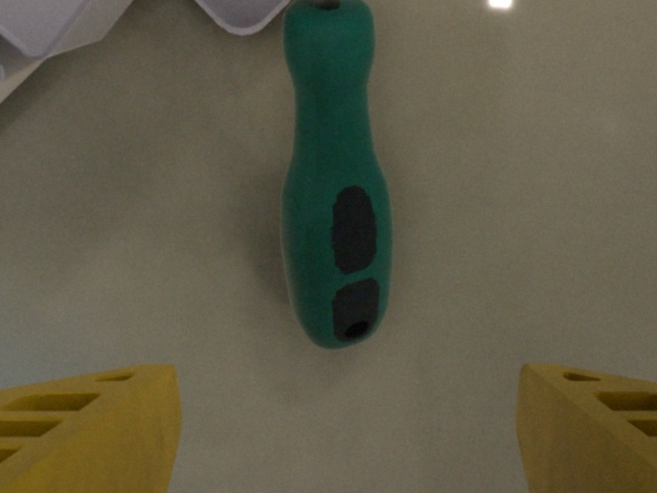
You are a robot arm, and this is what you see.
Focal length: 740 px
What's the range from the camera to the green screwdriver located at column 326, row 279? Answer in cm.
~18.9 cm
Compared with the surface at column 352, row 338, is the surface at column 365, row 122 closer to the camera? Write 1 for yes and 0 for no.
1
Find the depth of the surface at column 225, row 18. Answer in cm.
~19.0 cm
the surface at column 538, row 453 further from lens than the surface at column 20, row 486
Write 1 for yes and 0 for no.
1
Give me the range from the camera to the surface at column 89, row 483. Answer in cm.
~9.4 cm
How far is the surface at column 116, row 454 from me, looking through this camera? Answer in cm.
~10.3 cm
